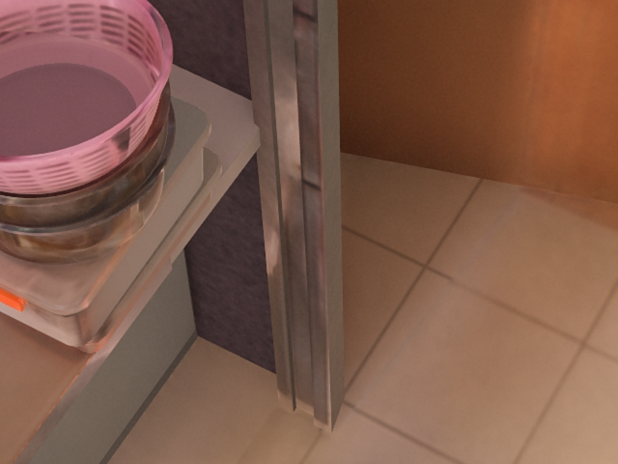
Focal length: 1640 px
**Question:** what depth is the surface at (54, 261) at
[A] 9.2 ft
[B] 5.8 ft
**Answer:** B

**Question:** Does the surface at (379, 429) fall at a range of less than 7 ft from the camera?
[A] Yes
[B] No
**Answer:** B

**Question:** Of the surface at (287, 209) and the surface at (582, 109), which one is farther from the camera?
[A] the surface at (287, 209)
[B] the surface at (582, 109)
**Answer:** B

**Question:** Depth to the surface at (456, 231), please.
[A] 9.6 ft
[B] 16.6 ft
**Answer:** A

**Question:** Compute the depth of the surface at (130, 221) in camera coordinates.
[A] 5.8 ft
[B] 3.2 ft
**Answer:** A

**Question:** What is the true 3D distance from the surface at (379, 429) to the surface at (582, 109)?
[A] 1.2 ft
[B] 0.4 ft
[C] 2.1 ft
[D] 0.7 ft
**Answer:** C

